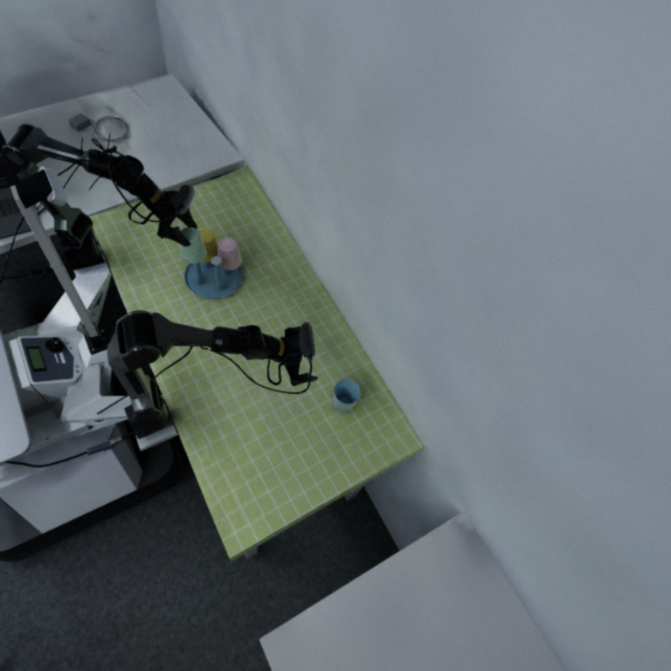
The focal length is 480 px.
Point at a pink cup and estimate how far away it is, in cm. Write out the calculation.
Pixel: (227, 253)
Edge pixels: (225, 237), (232, 269)
Apparent size = sqrt((232 - 225)**2 + (269 - 237)**2) = 33 px
True size ~ 10.2 cm
Depth = focal length * true size / apparent size = 480 * 10.2 / 33 = 148.4 cm
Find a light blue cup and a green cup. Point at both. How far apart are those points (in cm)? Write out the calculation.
Light blue cup: pixel (348, 397), depth ~ 141.9 cm
Green cup: pixel (195, 247), depth ~ 135.7 cm
Difference in the image plane ~ 60.8 cm
Depth difference = 141.9 - 135.7 = 6.2 cm
Total distance = sqrt(difference in the image plane**2 + depth difference**2) = sqrt(60.8**2 + 6.2**2) = 61.1 cm
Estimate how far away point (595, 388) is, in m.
0.76
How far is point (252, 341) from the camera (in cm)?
108.9
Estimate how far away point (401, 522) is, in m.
1.79
